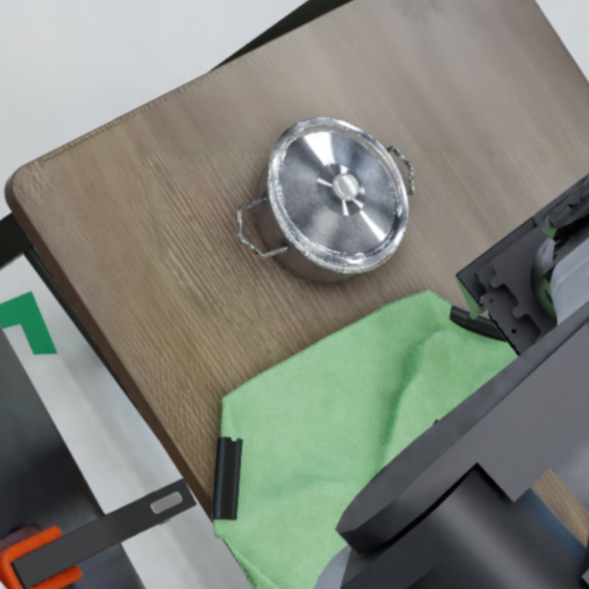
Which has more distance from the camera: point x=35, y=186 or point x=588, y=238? point x=35, y=186
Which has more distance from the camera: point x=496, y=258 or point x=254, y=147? point x=254, y=147
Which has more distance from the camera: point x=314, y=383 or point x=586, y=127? point x=586, y=127
